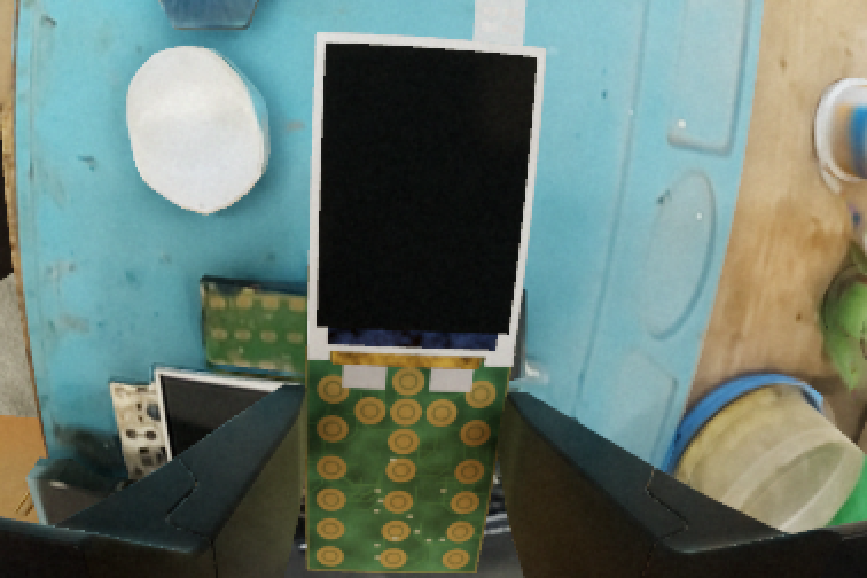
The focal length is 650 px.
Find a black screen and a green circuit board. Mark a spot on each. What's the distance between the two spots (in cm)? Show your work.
Black screen: pixel (466, 177), depth ≈ 9.0 cm
Green circuit board: pixel (434, 482), depth ≈ 11.0 cm
Gap in the image plane ≈ 5.0 cm
Depth gap = 11.0 - 9.0 = 2.0 cm
Total distance = √(gap in the image plane² + depth gap²) = √(5.0² + 2.0²) = 5.4 cm
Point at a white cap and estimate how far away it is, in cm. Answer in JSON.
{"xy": [193, 134], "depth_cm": 16.7}
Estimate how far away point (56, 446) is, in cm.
21.5
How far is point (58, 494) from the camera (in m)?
0.200
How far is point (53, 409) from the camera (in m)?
0.209
